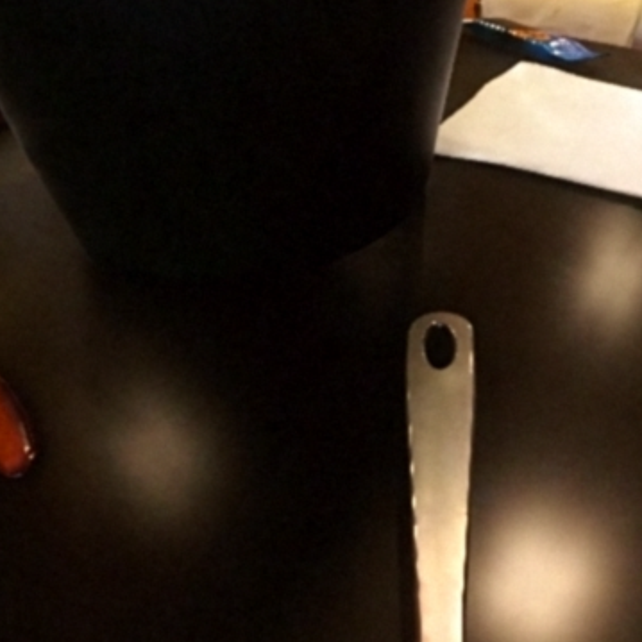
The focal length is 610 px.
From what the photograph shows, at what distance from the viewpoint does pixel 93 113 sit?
166mm

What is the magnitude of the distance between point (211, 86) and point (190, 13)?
2.3cm

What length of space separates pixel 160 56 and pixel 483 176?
0.168 m

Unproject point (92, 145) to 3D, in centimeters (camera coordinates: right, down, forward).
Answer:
(-7.2, -5.5, 17.7)

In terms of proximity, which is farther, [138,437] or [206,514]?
[138,437]

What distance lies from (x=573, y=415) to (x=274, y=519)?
3.41 inches

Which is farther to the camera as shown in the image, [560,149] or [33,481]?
[560,149]

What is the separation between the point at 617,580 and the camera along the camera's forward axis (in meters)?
0.119

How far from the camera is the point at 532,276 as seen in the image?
209mm

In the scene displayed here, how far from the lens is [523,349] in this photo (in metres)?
0.181

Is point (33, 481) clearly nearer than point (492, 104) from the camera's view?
Yes

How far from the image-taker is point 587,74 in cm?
38.7

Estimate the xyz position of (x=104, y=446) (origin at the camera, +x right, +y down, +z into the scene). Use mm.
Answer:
(-65, 36, 172)

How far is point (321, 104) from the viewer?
6.86 inches

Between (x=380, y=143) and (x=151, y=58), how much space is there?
0.269ft

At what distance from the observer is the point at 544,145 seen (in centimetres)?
28.3

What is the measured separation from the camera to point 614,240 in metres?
0.222

